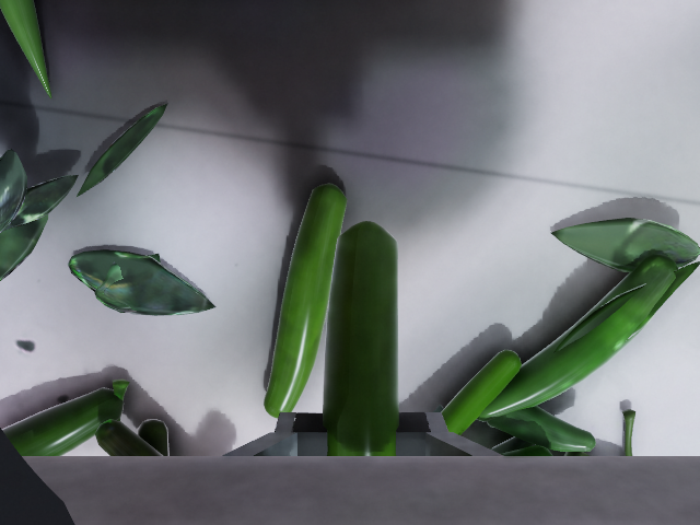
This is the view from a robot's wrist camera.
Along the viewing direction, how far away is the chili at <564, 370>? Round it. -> 12 inches
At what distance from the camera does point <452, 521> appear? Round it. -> 5 inches
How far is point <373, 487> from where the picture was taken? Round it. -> 5 inches
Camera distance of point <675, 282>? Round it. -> 12 inches
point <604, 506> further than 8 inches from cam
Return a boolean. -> false
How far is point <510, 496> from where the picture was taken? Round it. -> 5 inches
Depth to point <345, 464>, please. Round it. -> 6 inches
